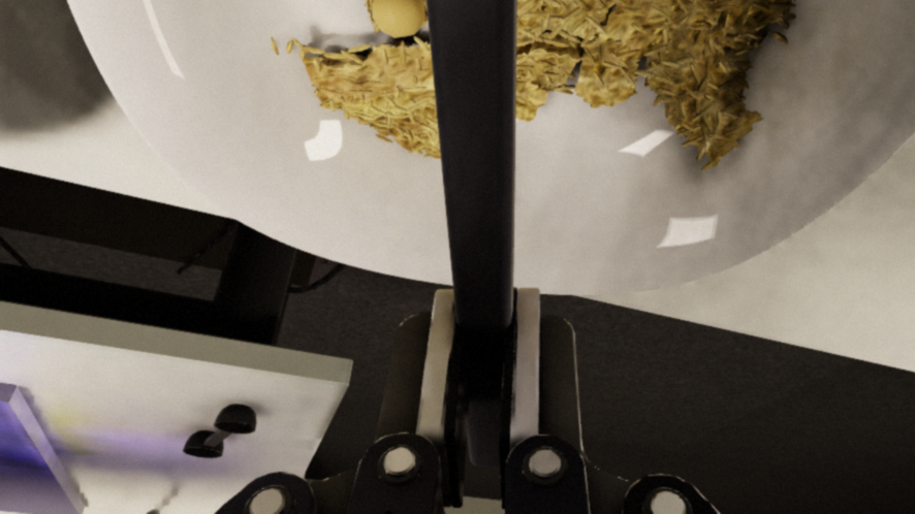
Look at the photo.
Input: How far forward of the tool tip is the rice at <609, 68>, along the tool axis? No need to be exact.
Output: 0.08 m
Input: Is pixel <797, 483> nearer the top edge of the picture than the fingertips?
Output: no
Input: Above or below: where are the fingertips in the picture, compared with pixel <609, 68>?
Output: below
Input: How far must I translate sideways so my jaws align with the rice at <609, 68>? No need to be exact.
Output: right 0.03 m
